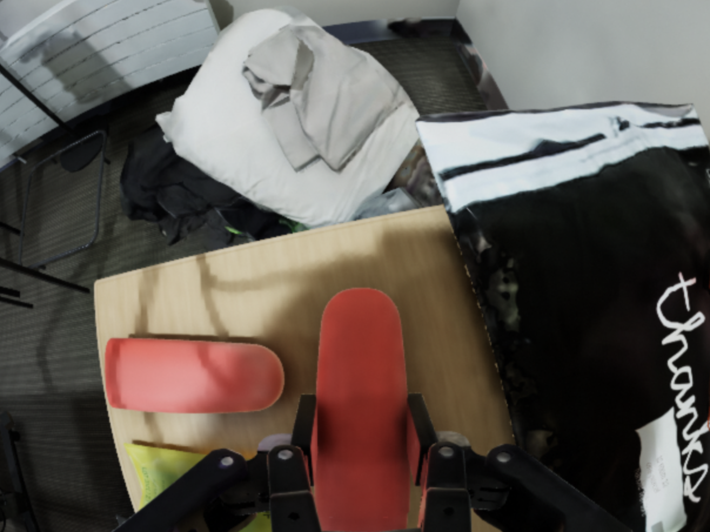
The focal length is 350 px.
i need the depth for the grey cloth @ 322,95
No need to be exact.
24 in
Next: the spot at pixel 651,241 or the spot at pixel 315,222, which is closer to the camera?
the spot at pixel 651,241
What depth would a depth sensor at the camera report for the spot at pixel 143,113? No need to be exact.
44 in
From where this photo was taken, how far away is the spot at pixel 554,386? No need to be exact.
6 in
